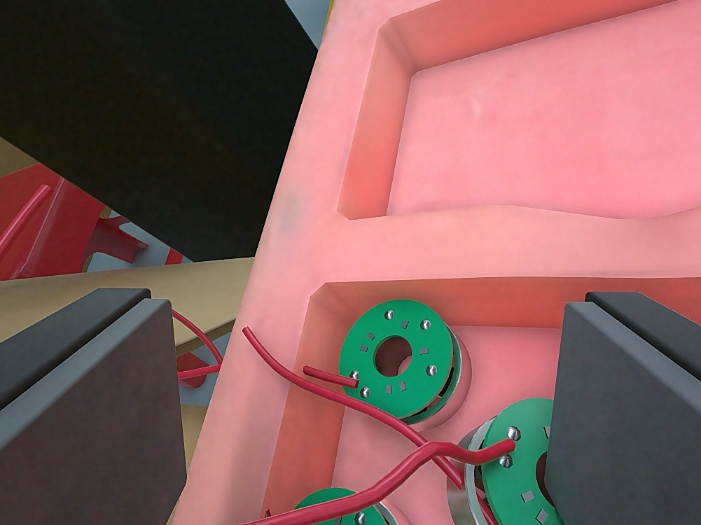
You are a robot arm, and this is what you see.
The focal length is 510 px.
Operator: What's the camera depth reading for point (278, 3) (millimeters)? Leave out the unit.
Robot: 385
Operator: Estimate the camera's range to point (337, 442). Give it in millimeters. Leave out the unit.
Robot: 106
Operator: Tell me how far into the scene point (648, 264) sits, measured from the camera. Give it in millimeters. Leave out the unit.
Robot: 75
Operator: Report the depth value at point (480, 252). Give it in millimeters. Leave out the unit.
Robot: 90
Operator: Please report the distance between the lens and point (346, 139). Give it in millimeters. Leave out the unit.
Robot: 122
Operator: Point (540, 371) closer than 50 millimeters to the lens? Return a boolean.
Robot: false
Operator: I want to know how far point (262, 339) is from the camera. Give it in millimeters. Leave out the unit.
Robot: 105
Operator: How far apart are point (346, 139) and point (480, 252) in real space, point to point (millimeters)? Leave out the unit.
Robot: 49
